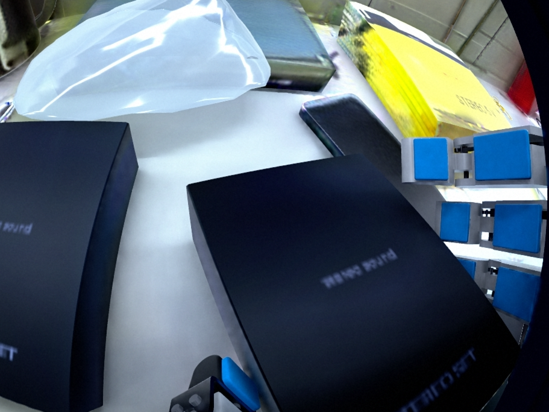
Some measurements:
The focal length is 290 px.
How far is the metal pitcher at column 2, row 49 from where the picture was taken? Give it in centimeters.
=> 19.6 centimeters.
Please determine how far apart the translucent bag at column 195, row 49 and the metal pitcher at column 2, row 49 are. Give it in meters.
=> 0.266 meters.
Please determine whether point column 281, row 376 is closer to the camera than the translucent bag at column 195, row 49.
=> Yes.
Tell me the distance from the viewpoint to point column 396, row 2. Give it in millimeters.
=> 391 millimeters.
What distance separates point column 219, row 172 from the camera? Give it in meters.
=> 0.221 meters.
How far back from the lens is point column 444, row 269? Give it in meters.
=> 0.133 meters.
